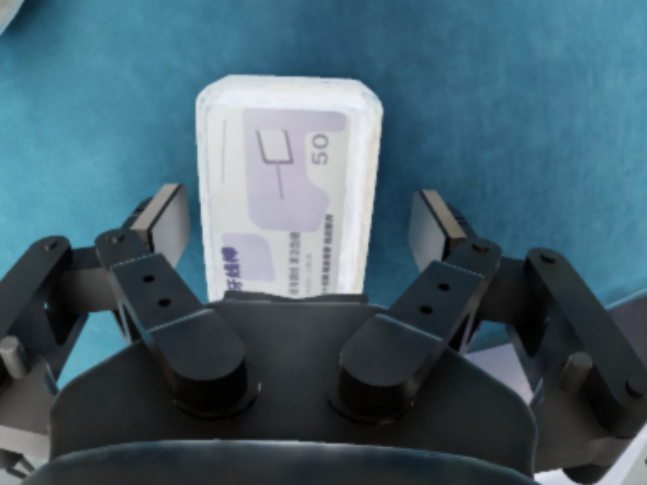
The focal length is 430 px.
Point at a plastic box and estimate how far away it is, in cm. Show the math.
Position in the image: (294, 133)
Edge pixels: (199, 189), (374, 182)
Apparent size = sqrt((374 - 199)^2 + (189 - 182)^2) = 175 px
Real size: about 5.8 cm
Depth = focal length * real size / apparent size = 430 * 5.8 / 175 = 14.3 cm
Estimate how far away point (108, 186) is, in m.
0.17
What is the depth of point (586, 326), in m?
0.07
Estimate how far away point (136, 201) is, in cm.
17.8
